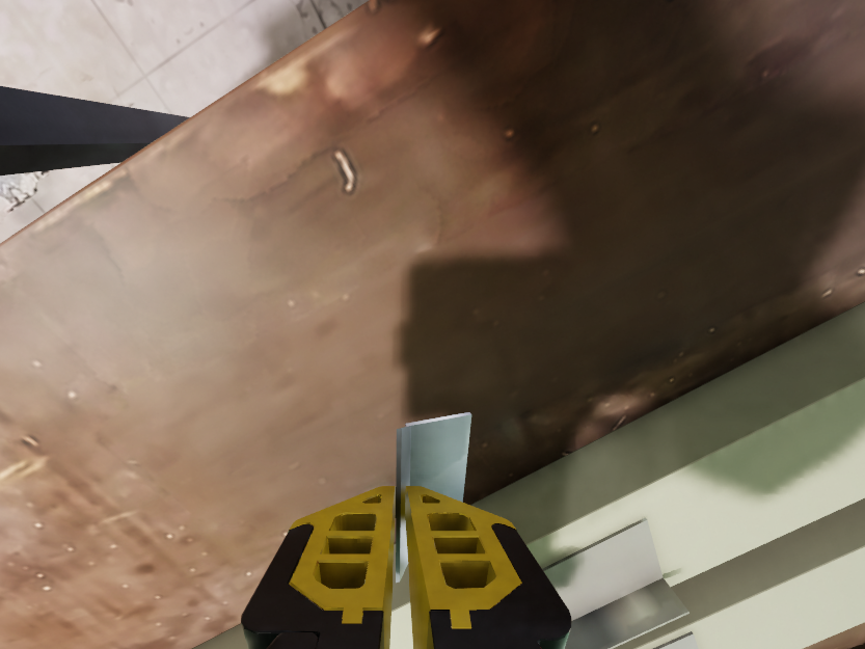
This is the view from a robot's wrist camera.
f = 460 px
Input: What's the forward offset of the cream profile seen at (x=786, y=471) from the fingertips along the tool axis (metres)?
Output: 0.049 metres
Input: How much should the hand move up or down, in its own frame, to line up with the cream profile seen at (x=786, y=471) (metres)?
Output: down by 0.032 metres
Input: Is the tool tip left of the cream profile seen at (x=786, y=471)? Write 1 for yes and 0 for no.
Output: 1
